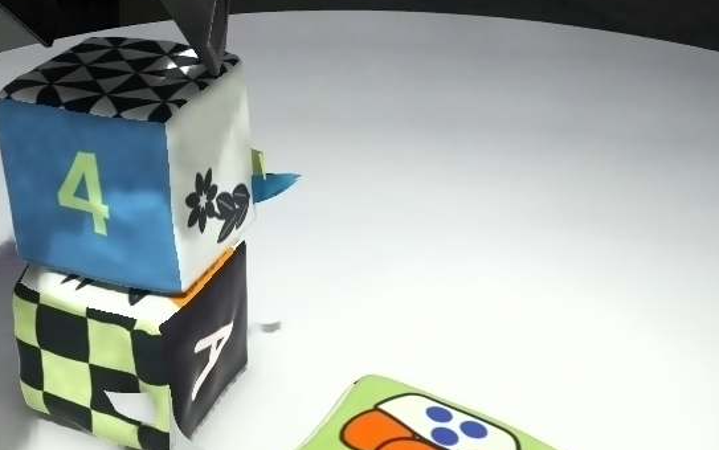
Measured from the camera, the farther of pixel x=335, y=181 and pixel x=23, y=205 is pixel x=335, y=181.
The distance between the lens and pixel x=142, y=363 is 39 centimetres.
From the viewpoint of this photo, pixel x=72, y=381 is 41 centimetres away.
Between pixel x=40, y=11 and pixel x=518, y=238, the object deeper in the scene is pixel x=518, y=238.
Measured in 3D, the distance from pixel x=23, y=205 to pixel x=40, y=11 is 8 centimetres.
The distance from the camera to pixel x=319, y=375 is 48 centimetres.
